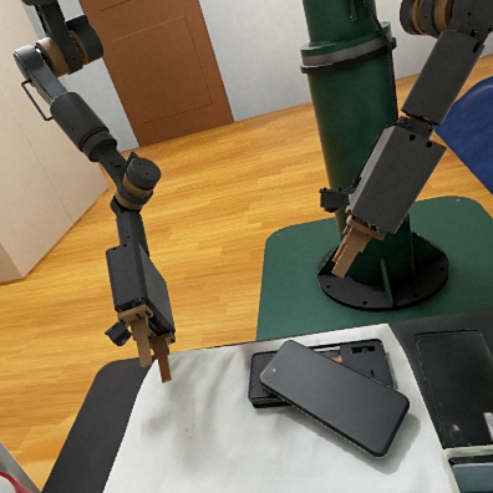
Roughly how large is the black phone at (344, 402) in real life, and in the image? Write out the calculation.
Real size ≈ 17.1 cm
Edges: (267, 364), (398, 430)
Size in pixels = √((398 − 267)² + (430 − 364)²) = 147 px
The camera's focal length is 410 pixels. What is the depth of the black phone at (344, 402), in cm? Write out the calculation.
Distance = focal length × real size ÷ size in pixels = 410 × 17.1 ÷ 147 = 47.7 cm
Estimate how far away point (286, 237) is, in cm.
104.4
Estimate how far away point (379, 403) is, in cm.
46.0
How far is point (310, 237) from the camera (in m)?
1.011
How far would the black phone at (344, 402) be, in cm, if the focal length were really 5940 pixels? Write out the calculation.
Distance = focal length × real size ÷ size in pixels = 5940 × 17.1 ÷ 147 = 691.0 cm
